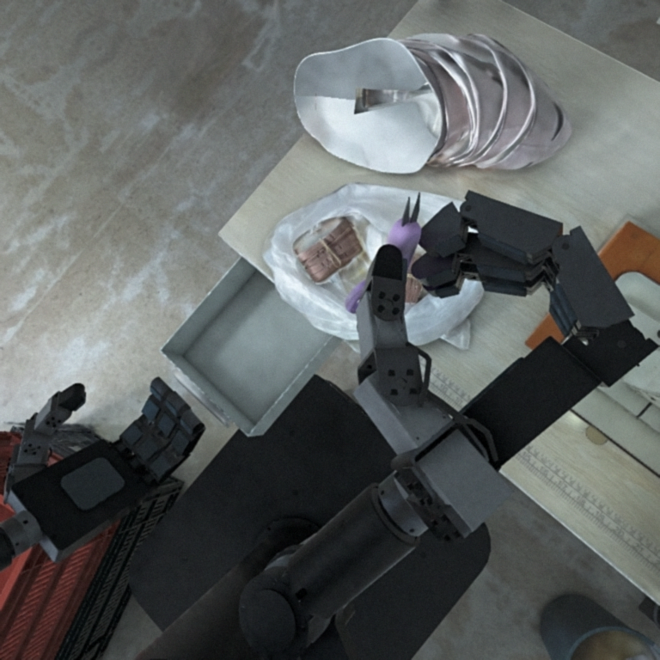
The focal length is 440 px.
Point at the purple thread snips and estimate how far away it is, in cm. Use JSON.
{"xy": [405, 241], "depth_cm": 25.6}
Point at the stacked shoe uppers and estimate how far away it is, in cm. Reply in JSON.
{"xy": [346, 132], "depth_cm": 64.4}
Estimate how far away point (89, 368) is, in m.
1.531
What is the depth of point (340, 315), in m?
0.579
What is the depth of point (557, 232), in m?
0.243
